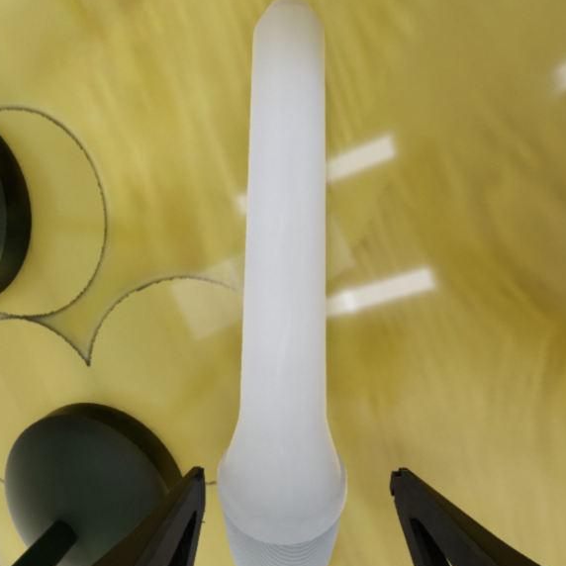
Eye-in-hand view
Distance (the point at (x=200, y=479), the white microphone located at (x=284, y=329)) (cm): 6
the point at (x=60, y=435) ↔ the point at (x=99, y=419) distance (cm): 2
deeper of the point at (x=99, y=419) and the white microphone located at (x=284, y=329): point at (x=99, y=419)
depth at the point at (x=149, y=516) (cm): 7
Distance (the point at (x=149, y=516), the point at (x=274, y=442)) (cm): 4
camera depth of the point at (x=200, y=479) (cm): 9
